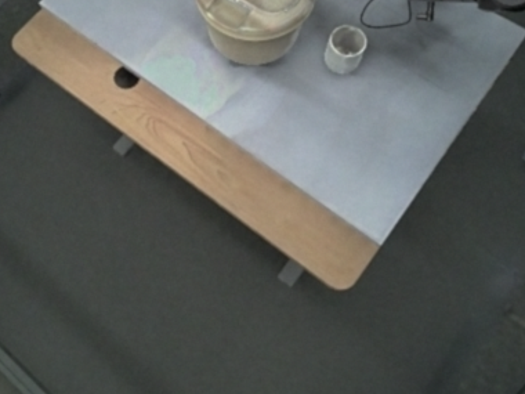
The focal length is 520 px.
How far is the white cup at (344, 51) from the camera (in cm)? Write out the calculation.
Actual size ≈ 8.6 cm
Edges: (337, 73), (353, 26)
Apparent size = √((353 - 337)² + (73 - 26)²) = 50 px
Distance from the camera = focal length · actual size / apparent size = 520 · 8.6 / 50 = 89.4 cm
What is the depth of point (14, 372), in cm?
138.8
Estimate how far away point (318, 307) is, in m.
1.428
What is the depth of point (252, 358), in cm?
139.0
